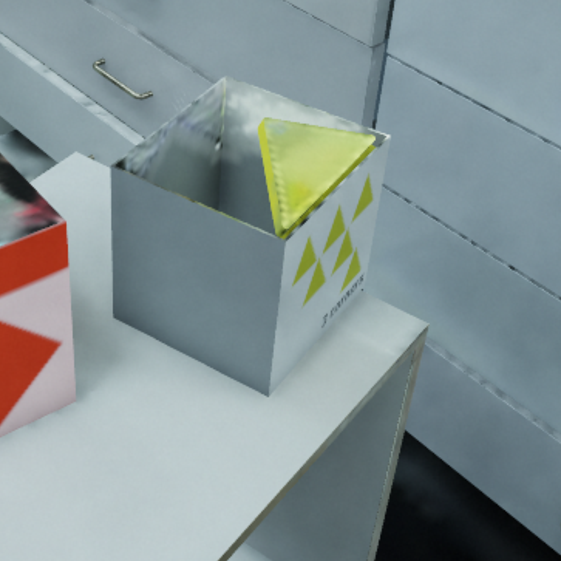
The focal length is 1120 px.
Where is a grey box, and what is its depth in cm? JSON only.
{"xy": [220, 204], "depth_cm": 75.3}
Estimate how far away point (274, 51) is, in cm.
119.6
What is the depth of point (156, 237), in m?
0.627
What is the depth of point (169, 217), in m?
0.612
